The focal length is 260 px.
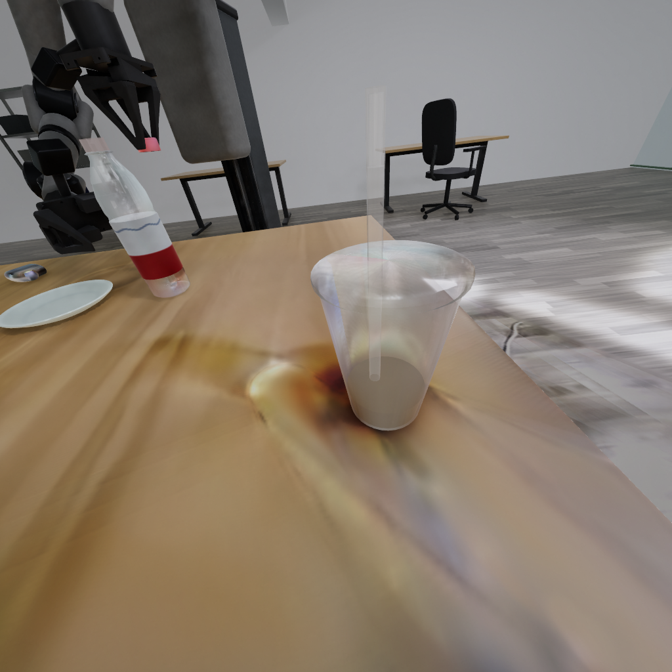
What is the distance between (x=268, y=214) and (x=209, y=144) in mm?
248

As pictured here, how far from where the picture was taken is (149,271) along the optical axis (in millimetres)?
400

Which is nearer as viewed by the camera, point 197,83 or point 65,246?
point 65,246

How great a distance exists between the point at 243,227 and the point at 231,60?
39.6cm

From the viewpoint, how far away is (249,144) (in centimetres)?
68.2

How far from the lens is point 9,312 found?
0.425 m

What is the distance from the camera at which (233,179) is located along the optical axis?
79.8 centimetres

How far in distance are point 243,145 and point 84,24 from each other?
35.7 cm

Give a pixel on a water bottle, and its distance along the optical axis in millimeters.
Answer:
[167, 278], 415 millimeters

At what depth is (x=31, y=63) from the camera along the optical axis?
1.821 feet

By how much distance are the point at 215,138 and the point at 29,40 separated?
36.6cm

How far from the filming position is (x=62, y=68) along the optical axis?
0.365 m

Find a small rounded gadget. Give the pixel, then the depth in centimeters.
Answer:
(32, 273), 57.3 centimeters

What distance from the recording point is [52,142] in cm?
38.2

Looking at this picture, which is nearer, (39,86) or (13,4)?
(13,4)

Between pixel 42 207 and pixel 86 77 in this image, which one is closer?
pixel 86 77

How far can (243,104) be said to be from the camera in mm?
701

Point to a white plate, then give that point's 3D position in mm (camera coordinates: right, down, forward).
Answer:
[16,317], at (-514, -30, 420)

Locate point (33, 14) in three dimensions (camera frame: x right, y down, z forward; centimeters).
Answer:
(-58.2, -61.8, 50.2)

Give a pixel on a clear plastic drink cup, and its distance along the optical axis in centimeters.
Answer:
(381, 303), 12.1 centimeters

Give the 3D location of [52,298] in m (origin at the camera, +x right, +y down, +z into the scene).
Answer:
(-0.512, -0.068, 0.471)
